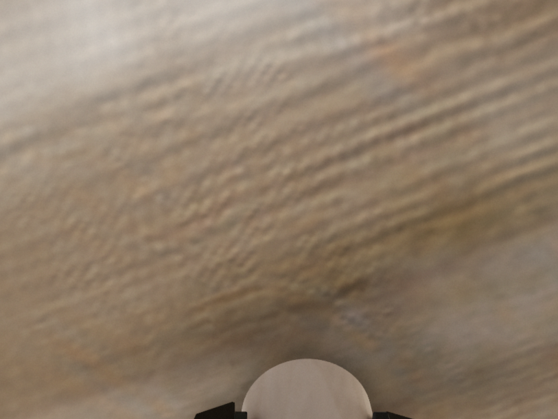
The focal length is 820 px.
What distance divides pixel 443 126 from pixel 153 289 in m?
0.075

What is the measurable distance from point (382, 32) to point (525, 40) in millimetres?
30

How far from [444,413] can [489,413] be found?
0.43 inches

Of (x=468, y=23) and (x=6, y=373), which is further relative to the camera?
(x=6, y=373)

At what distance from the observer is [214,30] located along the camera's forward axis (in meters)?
0.171

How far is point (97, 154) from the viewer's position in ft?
0.584

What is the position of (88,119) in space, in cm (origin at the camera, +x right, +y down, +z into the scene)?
(-4.1, -1.9, 17.6)

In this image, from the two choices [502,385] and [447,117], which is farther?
[502,385]

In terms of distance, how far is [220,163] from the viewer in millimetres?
180

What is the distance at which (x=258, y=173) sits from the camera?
0.181 metres

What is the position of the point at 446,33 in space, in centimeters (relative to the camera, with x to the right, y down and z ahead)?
(3.5, -3.7, 17.3)

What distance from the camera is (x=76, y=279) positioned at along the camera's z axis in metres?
0.187

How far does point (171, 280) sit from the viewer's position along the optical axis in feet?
0.617

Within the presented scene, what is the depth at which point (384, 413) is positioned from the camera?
0.536 ft

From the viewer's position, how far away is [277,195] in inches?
7.18

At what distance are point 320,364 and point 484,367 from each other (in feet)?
0.152

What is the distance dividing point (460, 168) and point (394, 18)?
0.036 meters

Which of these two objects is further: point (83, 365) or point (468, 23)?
point (83, 365)

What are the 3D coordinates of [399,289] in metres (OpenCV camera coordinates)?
(0.028, 0.018, 0.191)

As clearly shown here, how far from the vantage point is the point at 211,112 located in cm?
17.6
